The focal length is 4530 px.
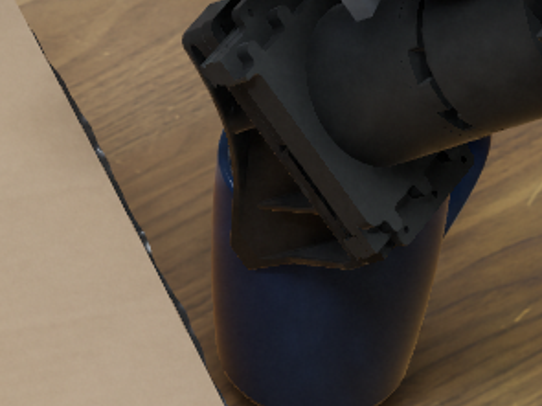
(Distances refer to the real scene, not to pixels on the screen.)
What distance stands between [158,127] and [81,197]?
0.190 metres

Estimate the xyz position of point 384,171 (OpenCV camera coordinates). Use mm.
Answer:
(38, -10, 1510)

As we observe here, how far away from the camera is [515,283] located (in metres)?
1.725

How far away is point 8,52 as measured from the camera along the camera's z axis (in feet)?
5.212

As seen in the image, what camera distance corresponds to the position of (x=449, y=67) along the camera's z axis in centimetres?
144.8

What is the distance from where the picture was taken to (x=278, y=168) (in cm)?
154.9

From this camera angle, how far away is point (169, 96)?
5.750 ft

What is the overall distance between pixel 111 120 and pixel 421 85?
0.302 m

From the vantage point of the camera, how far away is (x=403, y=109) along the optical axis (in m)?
1.470

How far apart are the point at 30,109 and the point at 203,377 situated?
121 millimetres

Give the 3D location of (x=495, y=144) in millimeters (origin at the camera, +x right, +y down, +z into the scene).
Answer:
(87, -23, 1766)

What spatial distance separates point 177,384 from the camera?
4.974ft

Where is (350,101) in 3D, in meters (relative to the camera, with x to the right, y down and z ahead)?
(0.026, -0.033, 1.483)

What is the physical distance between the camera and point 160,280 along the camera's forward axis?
154.3 cm

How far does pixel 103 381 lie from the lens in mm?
1507
